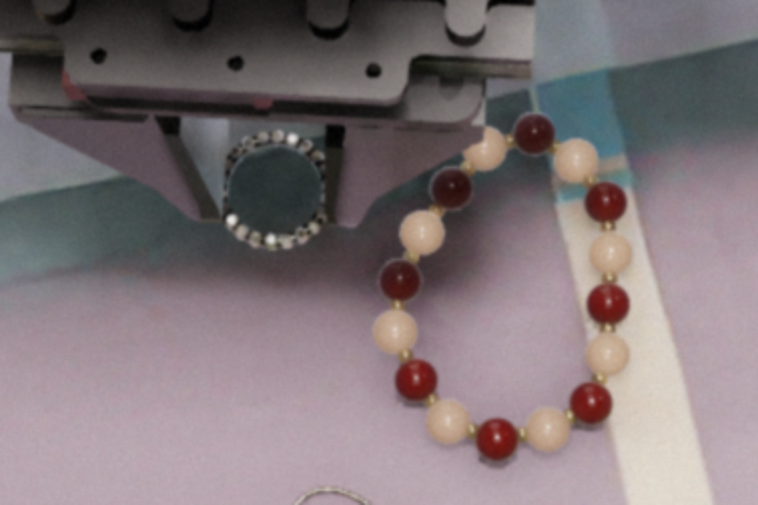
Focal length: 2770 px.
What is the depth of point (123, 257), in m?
0.523
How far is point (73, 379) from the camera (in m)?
0.519
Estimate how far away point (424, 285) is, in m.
0.522
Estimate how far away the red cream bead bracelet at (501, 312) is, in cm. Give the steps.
Actual span: about 6.2 cm
Edge pixels: (496, 460), (509, 134)
Span in the image = sqrt((509 - 496)^2 + (460 - 134)^2) = 326 px
Depth = focal length * actual span / span in the image = 2770 * 6.2 / 326 = 52.7 cm
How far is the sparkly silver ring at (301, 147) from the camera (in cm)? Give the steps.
Actual span: about 2.1 cm
Edge pixels: (271, 132), (275, 248)
Span in the image = sqrt((275 - 271)^2 + (248 - 132)^2) = 116 px
Depth = focal length * actual span / span in the image = 2770 * 2.1 / 116 = 50.1 cm
